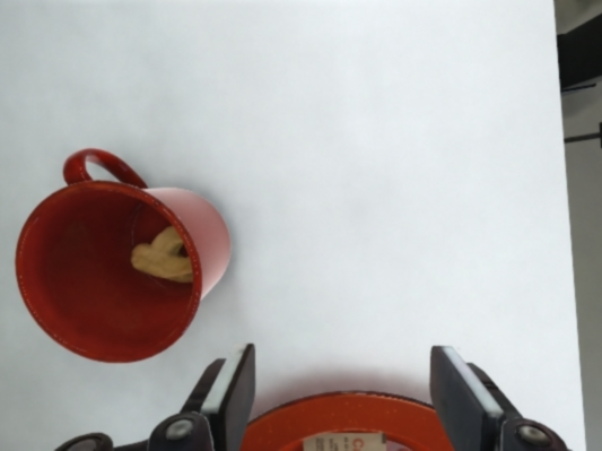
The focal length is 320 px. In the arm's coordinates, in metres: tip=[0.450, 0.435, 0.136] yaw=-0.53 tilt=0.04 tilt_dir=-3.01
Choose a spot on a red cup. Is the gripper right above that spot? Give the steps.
Red cup: at (89, 322)
Spot straight below the gripper: (334, 272)
Error right in the picture ~ -0.134 m
Error up in the picture ~ -0.010 m
Picture right, in the arm's axes = (cos(yaw), sin(yaw)) = (cos(-0.53), sin(-0.53)) = (0.863, -0.506)
Picture up, in the arm's axes = (-sin(yaw), cos(yaw)) = (0.506, 0.863)
Move = error right * picture right + error up * picture up = -0.134 * (0.863, -0.506) + (-0.010) * (0.506, 0.863) = (-0.121, 0.059) m
Target = tip + move = (0.450, 0.435) + (-0.121, 0.059) = (0.329, 0.494) m
Length of the move = sqrt((-0.121)**2 + 0.059**2) = 0.135 m
Lined up (within 0.02 m)? 0.135 >= 0.02, so no
